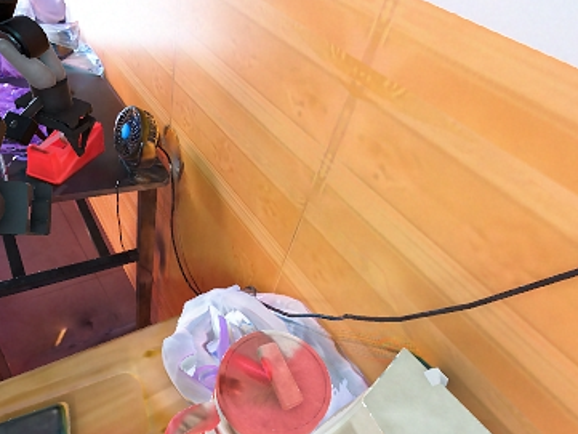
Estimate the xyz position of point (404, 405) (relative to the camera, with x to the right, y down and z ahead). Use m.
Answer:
(0.134, 0.220, 0.415)

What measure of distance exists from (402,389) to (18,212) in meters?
0.506

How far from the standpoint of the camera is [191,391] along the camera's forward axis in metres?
0.463

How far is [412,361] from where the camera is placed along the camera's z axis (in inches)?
15.37

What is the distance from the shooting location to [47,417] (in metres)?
0.424

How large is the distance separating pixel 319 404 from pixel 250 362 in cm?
6.9

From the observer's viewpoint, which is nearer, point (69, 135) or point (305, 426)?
point (305, 426)

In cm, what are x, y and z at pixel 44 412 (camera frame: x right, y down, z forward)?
(-29.3, 23.4, 42.7)

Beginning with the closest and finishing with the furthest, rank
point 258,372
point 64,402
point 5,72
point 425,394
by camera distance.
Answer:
point 258,372 → point 425,394 → point 64,402 → point 5,72

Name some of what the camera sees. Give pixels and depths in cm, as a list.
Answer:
- red tape dispenser (63, 160): 68.0 cm

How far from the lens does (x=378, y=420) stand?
45.1 cm

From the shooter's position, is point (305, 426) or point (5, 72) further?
point (5, 72)

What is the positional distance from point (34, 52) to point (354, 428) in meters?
0.679

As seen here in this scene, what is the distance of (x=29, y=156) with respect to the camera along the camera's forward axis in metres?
0.656

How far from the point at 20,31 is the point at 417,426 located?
75.6 centimetres

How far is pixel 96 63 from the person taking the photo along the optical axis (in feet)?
3.736

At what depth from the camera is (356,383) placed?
0.492m

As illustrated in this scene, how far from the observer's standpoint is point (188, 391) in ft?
1.518
